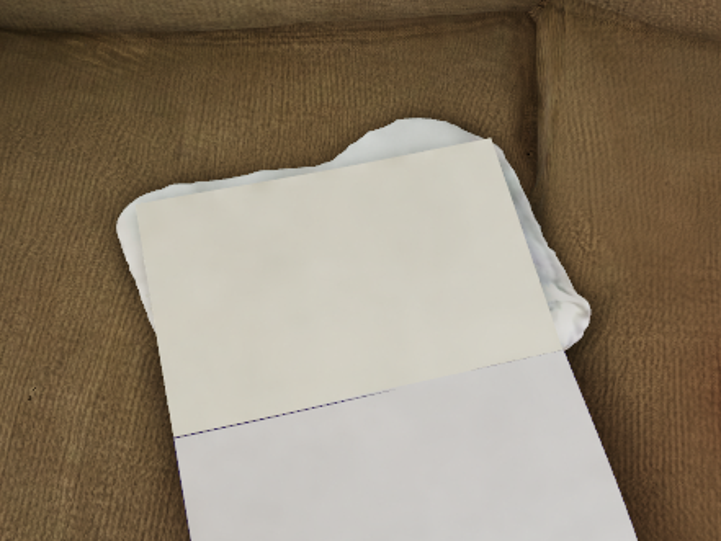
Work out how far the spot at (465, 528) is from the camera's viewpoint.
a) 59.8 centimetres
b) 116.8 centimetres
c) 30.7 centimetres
a
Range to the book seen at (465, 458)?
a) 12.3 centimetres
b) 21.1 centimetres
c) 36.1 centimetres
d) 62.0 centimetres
d
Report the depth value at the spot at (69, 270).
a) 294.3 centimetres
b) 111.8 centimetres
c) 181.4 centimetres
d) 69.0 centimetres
d
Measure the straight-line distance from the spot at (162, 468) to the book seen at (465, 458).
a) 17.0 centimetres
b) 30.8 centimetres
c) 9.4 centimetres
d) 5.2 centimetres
a
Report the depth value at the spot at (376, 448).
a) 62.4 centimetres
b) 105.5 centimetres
a
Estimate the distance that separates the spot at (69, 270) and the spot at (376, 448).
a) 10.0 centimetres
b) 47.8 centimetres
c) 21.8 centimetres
c
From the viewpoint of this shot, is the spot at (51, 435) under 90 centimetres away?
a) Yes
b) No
a
